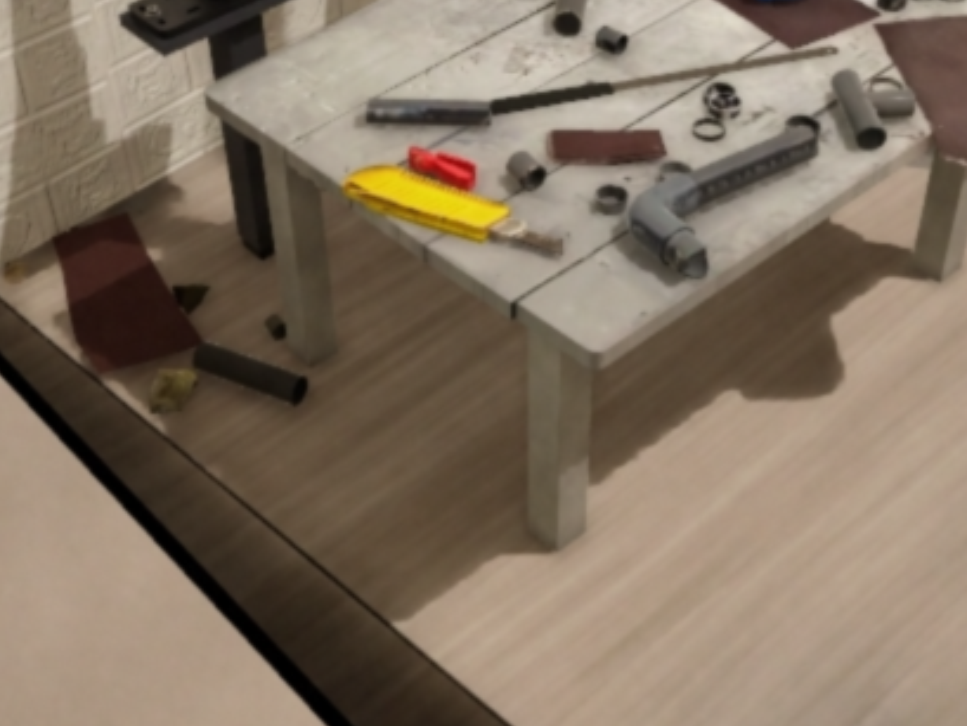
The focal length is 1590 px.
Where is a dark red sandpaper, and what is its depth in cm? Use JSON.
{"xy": [114, 299], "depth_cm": 173.9}
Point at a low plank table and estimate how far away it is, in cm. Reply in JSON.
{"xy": [317, 76], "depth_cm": 147.8}
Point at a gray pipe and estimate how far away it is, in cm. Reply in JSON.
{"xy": [748, 169], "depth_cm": 128.7}
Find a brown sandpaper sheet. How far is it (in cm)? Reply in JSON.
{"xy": [953, 69], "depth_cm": 141.4}
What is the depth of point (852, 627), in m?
1.353
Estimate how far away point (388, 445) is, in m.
1.549
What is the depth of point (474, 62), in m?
1.478
